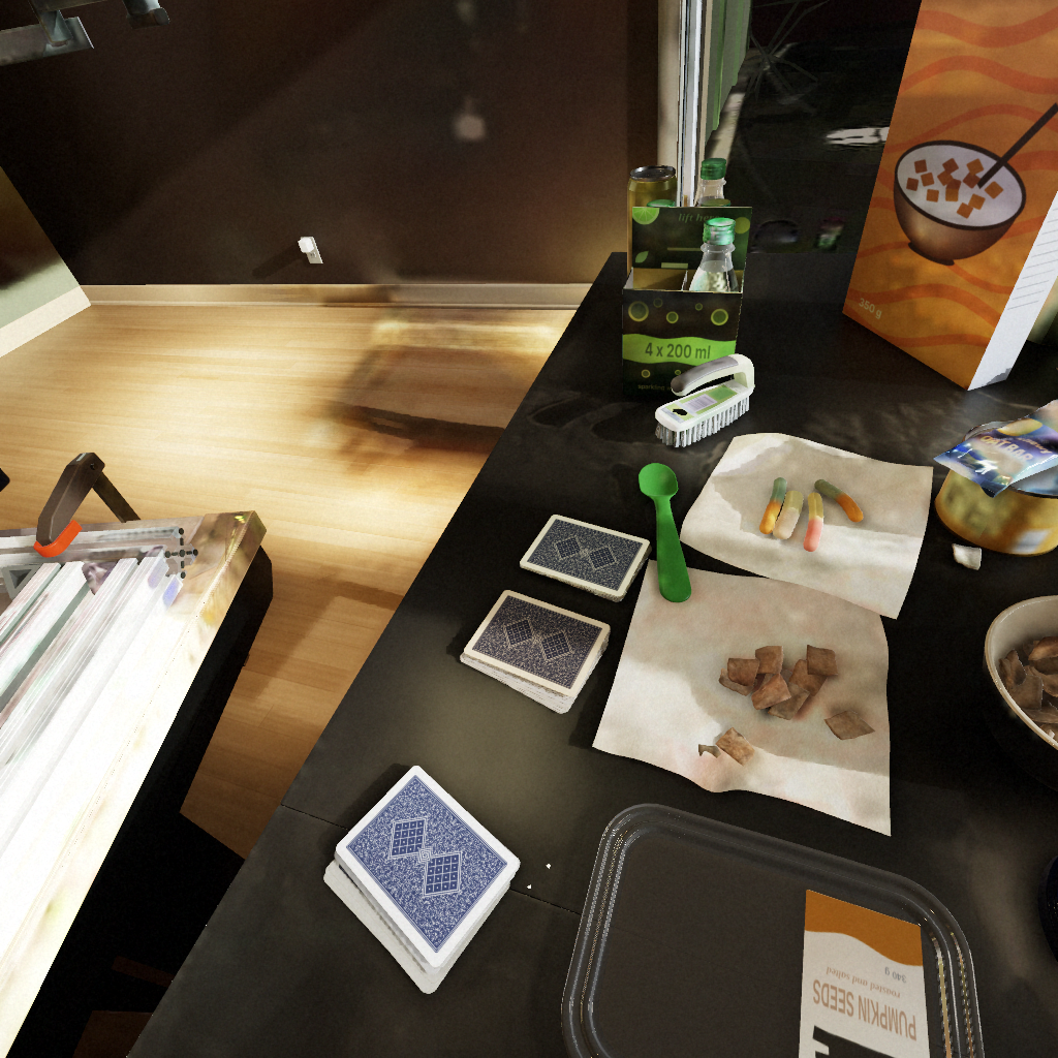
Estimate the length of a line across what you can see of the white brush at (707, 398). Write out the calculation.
Physical size ~ 10.4 cm
Edge pixels: (658, 423), (754, 375)
Size in the image = sqrt((754 - 658)**2 + (423 - 375)**2) = 107 px
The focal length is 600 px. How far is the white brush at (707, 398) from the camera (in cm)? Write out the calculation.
Distance from the camera = focal length * physical size / size in the image = 600 * 10.4 / 107 = 58.3 cm
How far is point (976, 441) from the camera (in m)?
0.42
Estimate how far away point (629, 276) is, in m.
0.59
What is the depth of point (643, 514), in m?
0.52
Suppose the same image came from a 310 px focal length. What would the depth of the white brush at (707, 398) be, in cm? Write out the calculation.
Distance from the camera = focal length * physical size / size in the image = 310 * 10.4 / 107 = 30.1 cm
